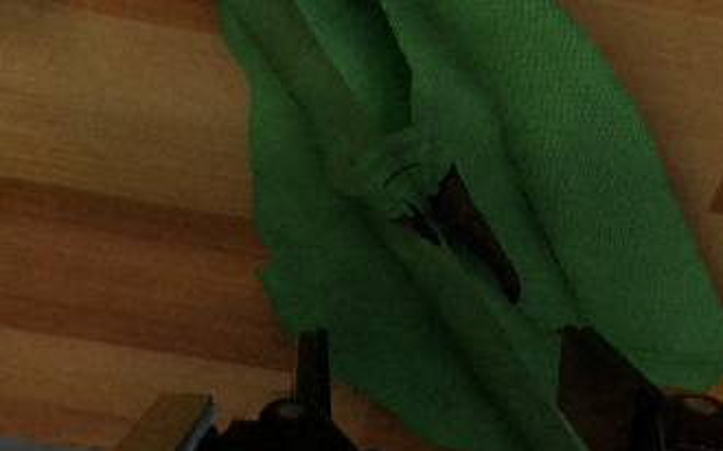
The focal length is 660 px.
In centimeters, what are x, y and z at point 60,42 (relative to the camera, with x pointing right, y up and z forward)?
(-9.7, 5.9, 20.5)

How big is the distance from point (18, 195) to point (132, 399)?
90mm

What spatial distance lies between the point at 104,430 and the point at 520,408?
6.37 inches

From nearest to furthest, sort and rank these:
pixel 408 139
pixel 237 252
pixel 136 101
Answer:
1. pixel 408 139
2. pixel 136 101
3. pixel 237 252

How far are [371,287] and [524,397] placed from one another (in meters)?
0.06

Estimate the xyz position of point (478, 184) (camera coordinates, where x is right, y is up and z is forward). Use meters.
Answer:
(0.033, 0.011, 0.191)

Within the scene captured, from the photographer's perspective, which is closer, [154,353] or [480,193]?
[480,193]

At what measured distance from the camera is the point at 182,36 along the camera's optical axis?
0.681ft

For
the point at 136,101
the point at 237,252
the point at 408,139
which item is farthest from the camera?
the point at 237,252

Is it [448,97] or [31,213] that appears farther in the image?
[31,213]

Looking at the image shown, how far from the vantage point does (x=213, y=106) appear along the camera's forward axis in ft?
0.71

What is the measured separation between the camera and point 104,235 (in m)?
0.23

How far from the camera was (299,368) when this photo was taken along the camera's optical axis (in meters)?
0.14

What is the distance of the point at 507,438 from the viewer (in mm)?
260

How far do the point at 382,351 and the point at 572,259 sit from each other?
73mm

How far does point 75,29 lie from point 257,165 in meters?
0.07

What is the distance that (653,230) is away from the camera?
22.7 cm

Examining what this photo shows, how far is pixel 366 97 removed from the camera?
174mm

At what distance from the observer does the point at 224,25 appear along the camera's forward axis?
20.6cm

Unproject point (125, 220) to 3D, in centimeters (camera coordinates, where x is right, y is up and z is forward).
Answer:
(-8.4, 0.2, 22.6)

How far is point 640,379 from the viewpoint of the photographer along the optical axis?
134 millimetres

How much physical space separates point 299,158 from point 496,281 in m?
0.07

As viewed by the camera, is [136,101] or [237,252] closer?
[136,101]
